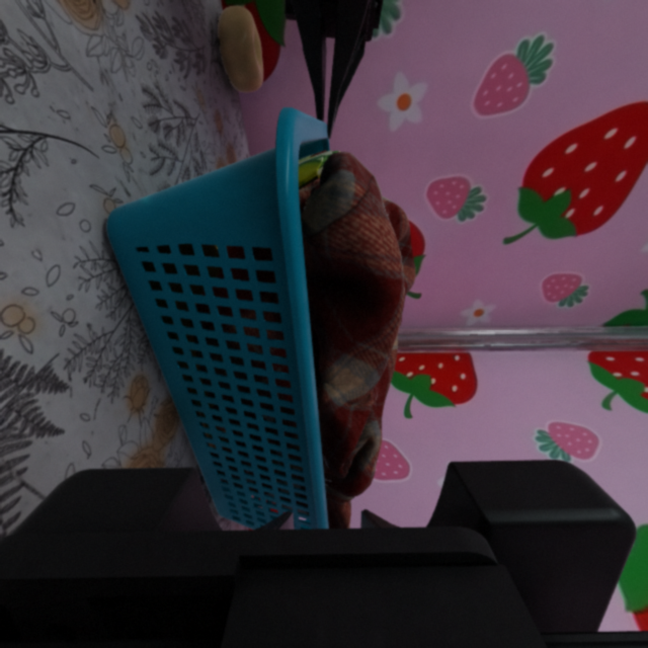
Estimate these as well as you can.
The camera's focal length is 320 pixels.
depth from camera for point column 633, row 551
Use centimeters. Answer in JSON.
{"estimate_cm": 38.2}

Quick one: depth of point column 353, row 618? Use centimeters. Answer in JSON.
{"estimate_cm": 3.1}

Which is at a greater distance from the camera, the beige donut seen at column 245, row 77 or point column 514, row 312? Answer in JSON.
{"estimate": "point column 514, row 312"}

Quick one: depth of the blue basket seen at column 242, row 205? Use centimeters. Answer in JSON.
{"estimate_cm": 13.4}

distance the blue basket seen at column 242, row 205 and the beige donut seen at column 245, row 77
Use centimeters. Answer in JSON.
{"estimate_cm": 29.5}

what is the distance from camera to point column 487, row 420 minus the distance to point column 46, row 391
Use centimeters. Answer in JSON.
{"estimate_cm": 39.6}

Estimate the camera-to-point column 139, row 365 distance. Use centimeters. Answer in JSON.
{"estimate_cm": 19.4}

